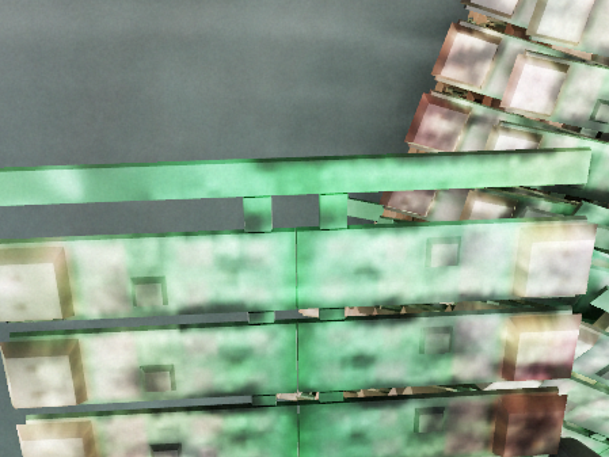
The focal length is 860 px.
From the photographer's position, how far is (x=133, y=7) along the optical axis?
15.9cm

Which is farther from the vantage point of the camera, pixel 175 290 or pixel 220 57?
pixel 220 57

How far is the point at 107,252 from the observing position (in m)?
0.091

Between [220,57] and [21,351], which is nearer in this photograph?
[21,351]

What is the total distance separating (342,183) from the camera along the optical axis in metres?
0.089

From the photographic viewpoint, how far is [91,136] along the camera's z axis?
17.0 centimetres

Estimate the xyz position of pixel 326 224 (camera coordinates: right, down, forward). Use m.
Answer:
(0.002, 0.000, 0.091)

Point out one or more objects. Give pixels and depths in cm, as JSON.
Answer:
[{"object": "circuit board panel", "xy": [475, 259], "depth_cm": 9.5}]

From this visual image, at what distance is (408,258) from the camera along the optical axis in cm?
9.4

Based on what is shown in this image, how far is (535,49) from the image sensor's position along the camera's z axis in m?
0.133

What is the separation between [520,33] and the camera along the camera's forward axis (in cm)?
14.5

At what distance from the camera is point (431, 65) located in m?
0.169

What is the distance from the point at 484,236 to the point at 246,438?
0.038 meters

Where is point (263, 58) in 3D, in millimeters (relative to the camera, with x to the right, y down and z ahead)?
(-8, -33, 166)

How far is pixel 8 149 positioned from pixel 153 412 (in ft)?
0.287

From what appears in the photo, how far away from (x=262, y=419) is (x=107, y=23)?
89 mm

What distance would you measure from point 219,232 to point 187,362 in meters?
0.017

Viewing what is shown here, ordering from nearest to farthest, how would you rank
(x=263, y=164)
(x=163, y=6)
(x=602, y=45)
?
(x=263, y=164) → (x=602, y=45) → (x=163, y=6)
